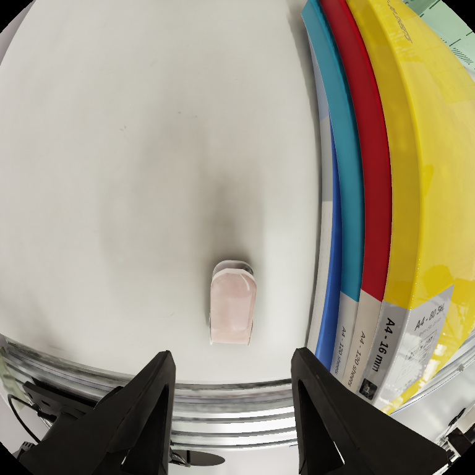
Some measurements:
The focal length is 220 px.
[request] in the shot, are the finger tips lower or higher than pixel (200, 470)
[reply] higher
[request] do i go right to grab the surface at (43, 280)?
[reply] no
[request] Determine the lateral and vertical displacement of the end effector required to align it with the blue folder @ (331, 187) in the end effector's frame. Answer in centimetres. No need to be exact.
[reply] right by 6, up by 7
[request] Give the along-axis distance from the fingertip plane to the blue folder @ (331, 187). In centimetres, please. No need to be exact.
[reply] 6
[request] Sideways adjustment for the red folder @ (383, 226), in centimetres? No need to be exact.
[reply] right by 7
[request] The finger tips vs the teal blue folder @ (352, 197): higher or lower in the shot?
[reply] lower
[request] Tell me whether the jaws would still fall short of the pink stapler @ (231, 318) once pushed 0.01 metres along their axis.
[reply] yes
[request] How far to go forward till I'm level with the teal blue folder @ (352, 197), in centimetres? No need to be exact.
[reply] 4
